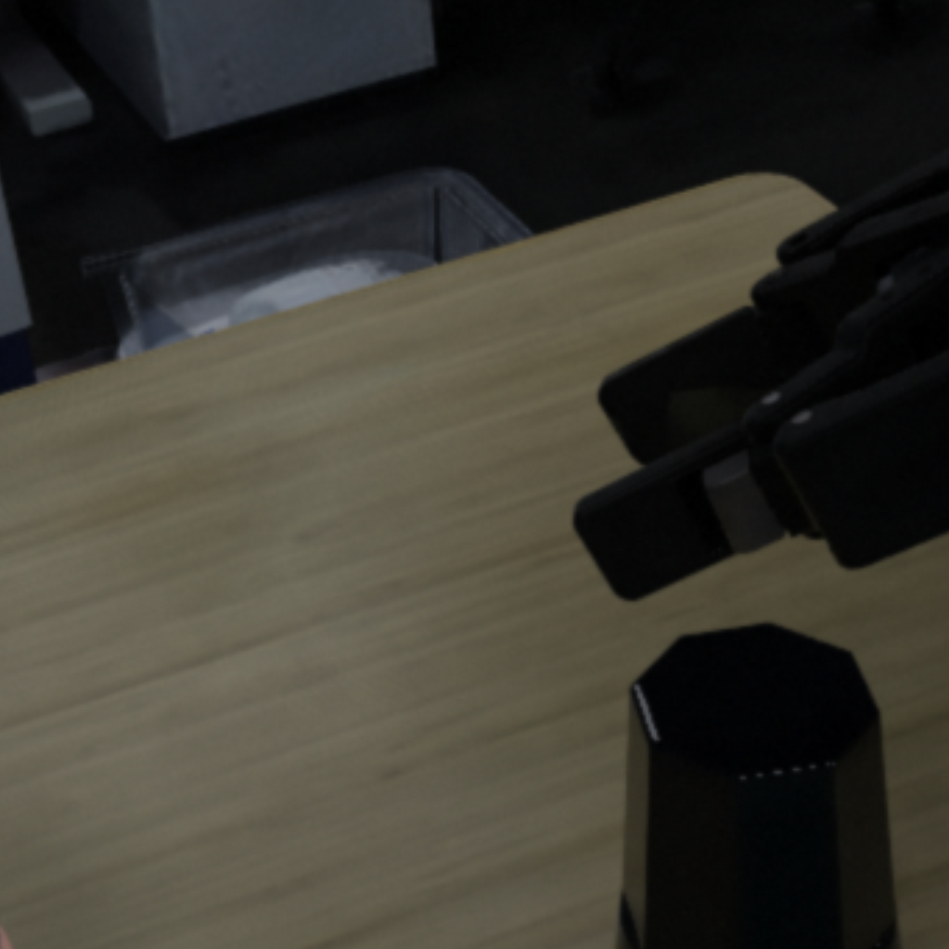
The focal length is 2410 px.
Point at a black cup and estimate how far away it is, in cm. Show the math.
Pixel: (713, 850)
Endpoints: (623, 818), (887, 818)
Apparent size = 887 - 623 = 264 px
Physical size ~ 5.9 cm
Depth = focal length * physical size / apparent size = 2410 * 5.9 / 264 = 53.9 cm
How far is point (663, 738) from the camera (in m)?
0.516
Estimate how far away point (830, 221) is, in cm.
52.9
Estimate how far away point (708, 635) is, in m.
0.544
